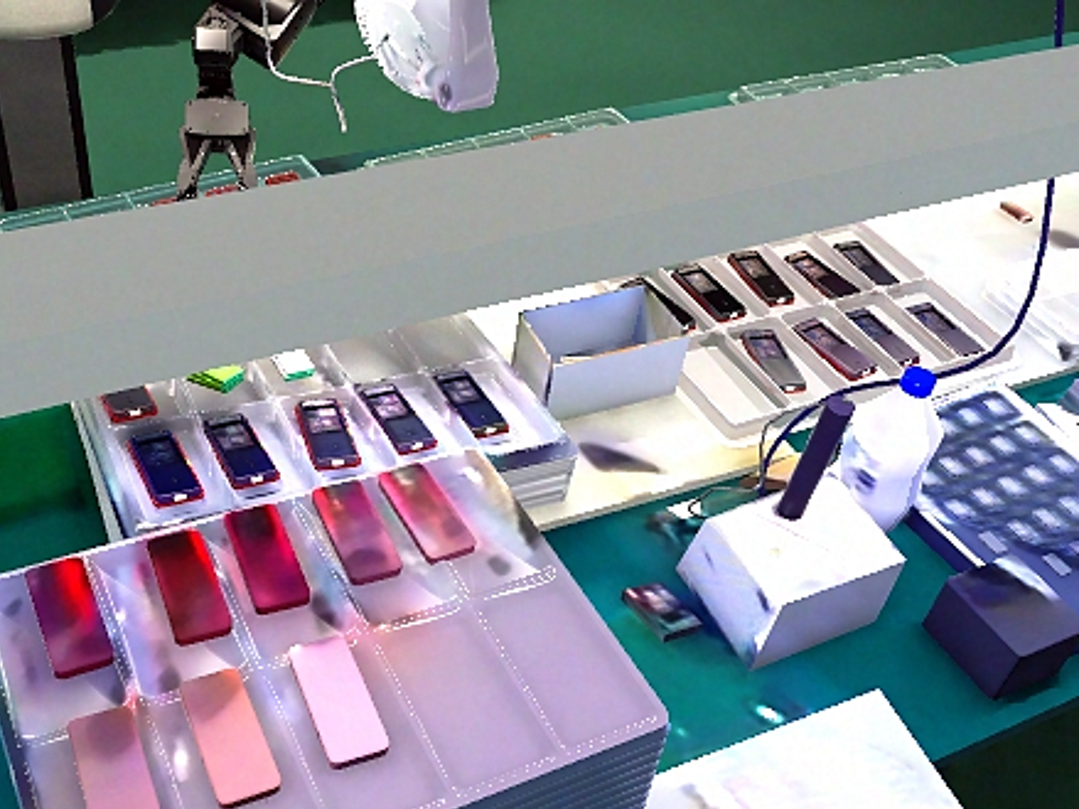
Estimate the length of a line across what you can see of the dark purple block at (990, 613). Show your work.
True size ≈ 15.0 cm
Opposite edges: (952, 575), (1053, 676)
Size in the image = √((1053 − 952)² + (676 − 575)²) = 143 px
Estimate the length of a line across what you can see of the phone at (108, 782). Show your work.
True size ≈ 4.8 cm
Opposite edges: (83, 789), (149, 771)
Size in the image = √((149 − 83)² + (789 − 771)²) = 68 px
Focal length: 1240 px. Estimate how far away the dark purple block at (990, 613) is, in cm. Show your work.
Distance from the camera = focal length × true size ÷ size in the image = 1240 × 15.0 ÷ 143 = 130.1 cm
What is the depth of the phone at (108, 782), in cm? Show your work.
Distance from the camera = focal length × true size ÷ size in the image = 1240 × 4.8 ÷ 68 = 87.5 cm
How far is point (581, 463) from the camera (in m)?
1.454
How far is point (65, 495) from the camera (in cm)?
136.5
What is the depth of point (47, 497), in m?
1.360
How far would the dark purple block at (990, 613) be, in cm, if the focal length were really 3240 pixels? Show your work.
Distance from the camera = focal length × true size ÷ size in the image = 3240 × 15.0 ÷ 143 = 339.9 cm
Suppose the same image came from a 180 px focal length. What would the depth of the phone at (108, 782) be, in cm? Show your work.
Distance from the camera = focal length × true size ÷ size in the image = 180 × 4.8 ÷ 68 = 12.7 cm
